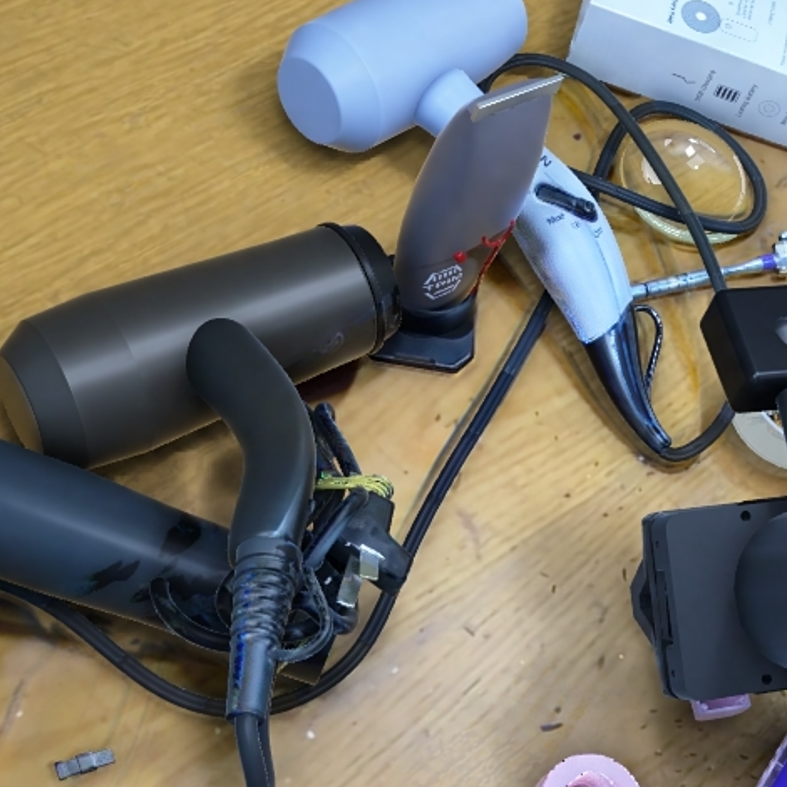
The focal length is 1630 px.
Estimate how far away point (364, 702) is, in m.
0.631
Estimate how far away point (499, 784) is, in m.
0.632
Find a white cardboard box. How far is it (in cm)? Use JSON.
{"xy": [712, 41], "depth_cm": 77.5}
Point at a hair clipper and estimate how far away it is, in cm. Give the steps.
Position in the image: (441, 213)
Opposite edges: (423, 164), (520, 209)
Apparent span = sqrt((520 - 423)^2 + (209 - 164)^2) = 107 px
True span: about 4.4 cm
Depth = focal length * true span / apparent span = 1630 * 4.4 / 107 = 67.0 cm
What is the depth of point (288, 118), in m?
0.745
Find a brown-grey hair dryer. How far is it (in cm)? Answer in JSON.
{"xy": [76, 412], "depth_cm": 59.0}
